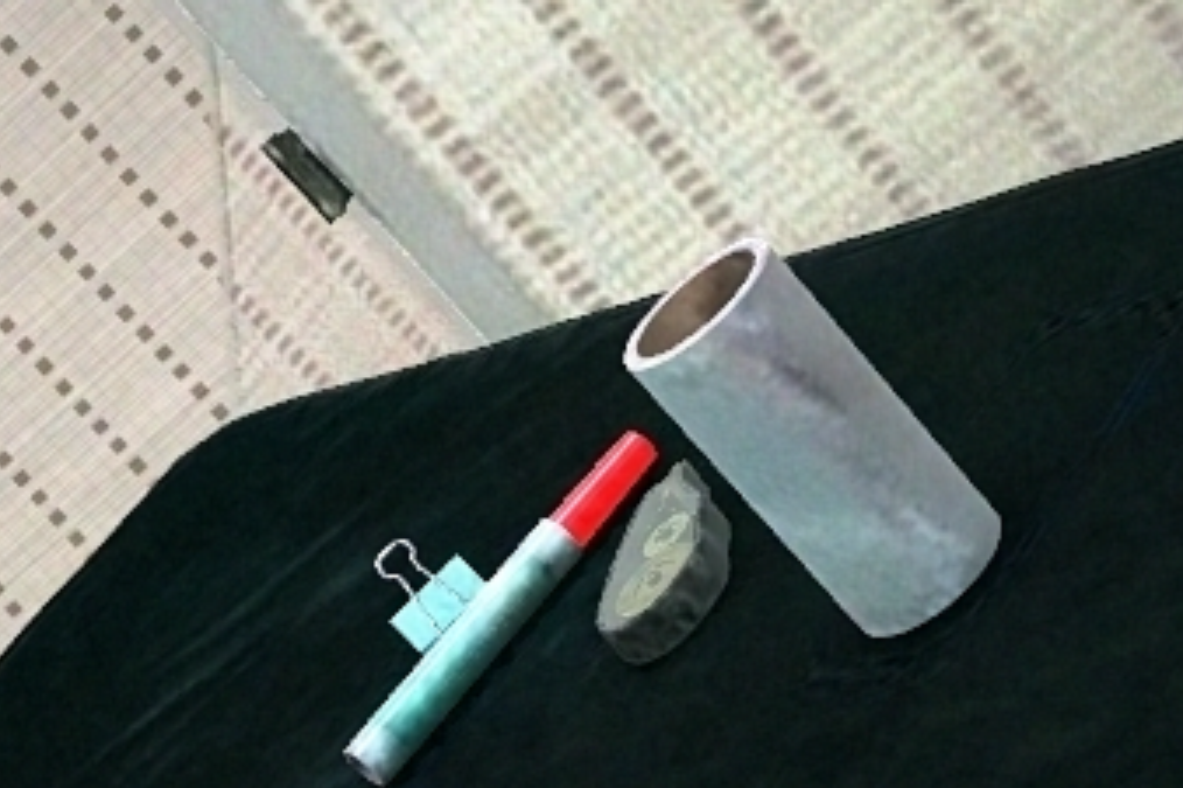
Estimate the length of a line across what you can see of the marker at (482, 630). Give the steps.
Physical size ≈ 10.3 cm
Edge pixels: (360, 773), (567, 532)
Apparent size = √((567 − 360)² + (773 − 532)²) = 318 px
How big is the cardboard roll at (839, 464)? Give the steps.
Physical size ≈ 10.6 cm
Edge pixels: (677, 283), (958, 597)
Apparent size = √((958 − 677)² + (597 − 283)²) = 421 px
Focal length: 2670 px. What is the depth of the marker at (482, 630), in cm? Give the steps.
Depth = focal length × physical size ÷ apparent size = 2670 × 10.3 ÷ 318 = 86.5 cm
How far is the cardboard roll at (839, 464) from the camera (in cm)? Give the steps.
Depth = focal length × physical size ÷ apparent size = 2670 × 10.6 ÷ 421 = 67.2 cm
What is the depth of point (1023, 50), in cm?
116.4
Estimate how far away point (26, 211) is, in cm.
164.7
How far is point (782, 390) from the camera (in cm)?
64.4
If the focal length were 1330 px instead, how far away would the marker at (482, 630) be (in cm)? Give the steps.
Depth = focal length × physical size ÷ apparent size = 1330 × 10.3 ÷ 318 = 43.1 cm
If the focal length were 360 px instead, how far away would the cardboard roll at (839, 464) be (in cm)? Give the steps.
Depth = focal length × physical size ÷ apparent size = 360 × 10.6 ÷ 421 = 9.1 cm
